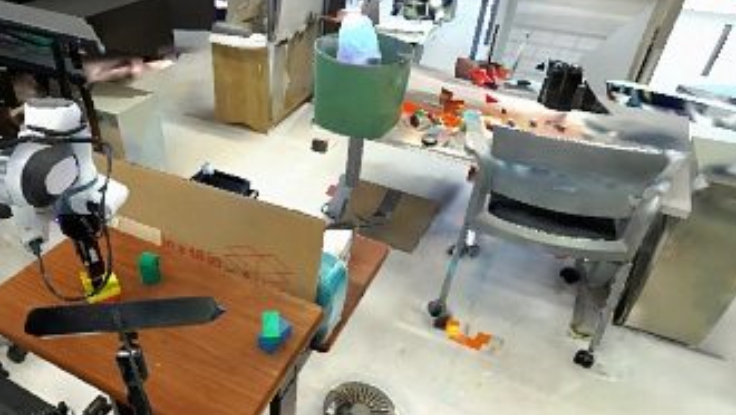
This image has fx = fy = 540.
> Any idea how far the spot at pixel column 262, row 273 is from the large cardboard panel near column 177, row 206?
It comes to 23.3 centimeters.
> the spot at pixel column 237, row 371 or the spot at pixel column 262, row 273 nearer to camera
The spot at pixel column 237, row 371 is nearer the lens.
> Pick the farther one: the green bin near column 355, row 99 or the large cardboard panel near column 177, row 206.
Probably the green bin.
> Please compute the straight-line distance between the grey chair near column 558, row 190 and the green bin near column 355, row 99.
It comes to 69.2 centimeters.
> If I drew a straight line from the spot at pixel column 273, row 257 to the spot at pixel column 572, row 146, how long would it be?
~98.5 centimeters
> How far from the camera would you say the grey chair near column 558, row 190 is?
I'd estimate 179.9 centimeters.
